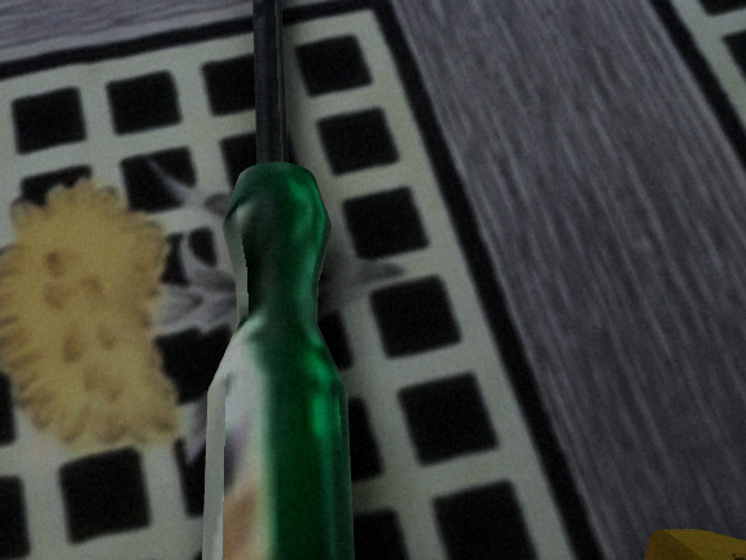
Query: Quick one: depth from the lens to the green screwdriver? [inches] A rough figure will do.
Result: 4 inches.
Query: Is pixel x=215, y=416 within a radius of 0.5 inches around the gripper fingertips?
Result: No.
